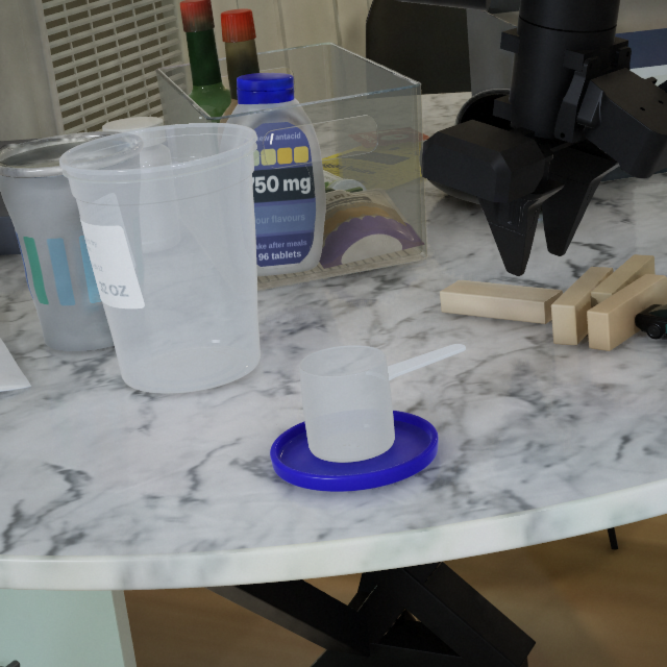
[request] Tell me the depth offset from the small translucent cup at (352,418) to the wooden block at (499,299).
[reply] about 19.3 cm
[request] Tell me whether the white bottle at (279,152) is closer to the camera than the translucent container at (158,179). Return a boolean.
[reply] false
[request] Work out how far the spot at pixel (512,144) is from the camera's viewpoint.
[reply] about 87.3 cm
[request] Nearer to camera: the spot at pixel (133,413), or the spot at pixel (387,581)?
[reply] the spot at pixel (133,413)
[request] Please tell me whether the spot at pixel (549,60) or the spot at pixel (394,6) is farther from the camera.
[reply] the spot at pixel (394,6)
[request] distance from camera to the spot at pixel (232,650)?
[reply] about 205.0 cm
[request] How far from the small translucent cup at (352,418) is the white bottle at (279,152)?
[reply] about 32.9 cm
